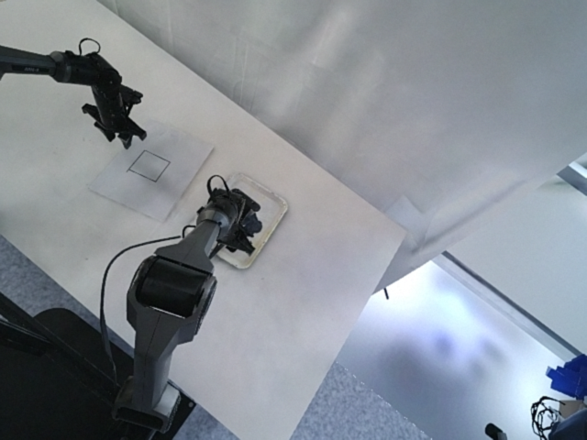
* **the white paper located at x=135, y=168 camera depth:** 37.2 in
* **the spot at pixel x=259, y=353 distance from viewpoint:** 31.8 in
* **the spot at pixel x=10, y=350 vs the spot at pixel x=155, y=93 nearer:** The spot at pixel x=10, y=350
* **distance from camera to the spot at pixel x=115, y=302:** 30.6 in
